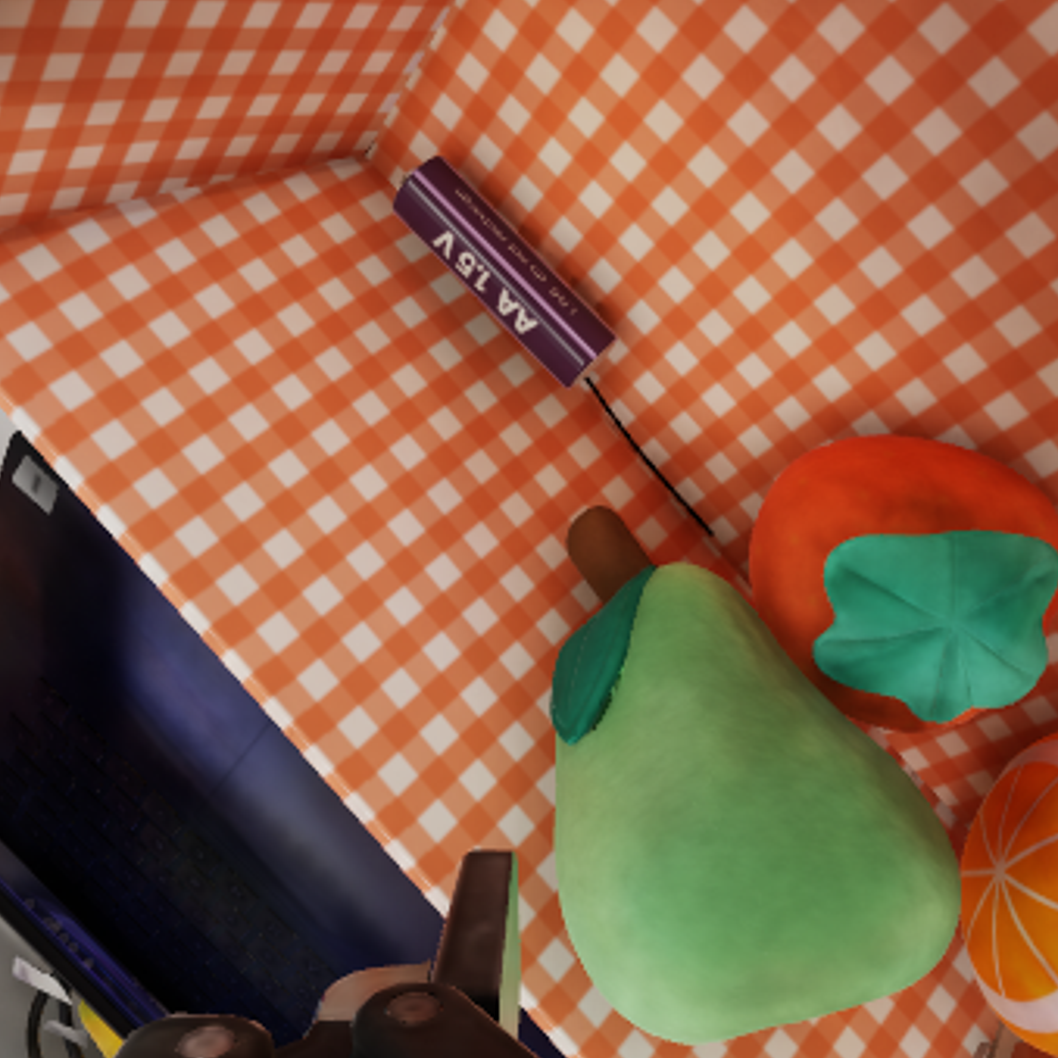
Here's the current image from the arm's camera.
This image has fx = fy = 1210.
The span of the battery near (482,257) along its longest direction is 51 millimetres.
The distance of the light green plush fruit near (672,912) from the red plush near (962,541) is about 73 millimetres.
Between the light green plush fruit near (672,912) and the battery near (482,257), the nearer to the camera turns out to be the light green plush fruit.
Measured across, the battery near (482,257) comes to 14 millimetres.
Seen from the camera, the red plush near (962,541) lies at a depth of 188 millimetres.
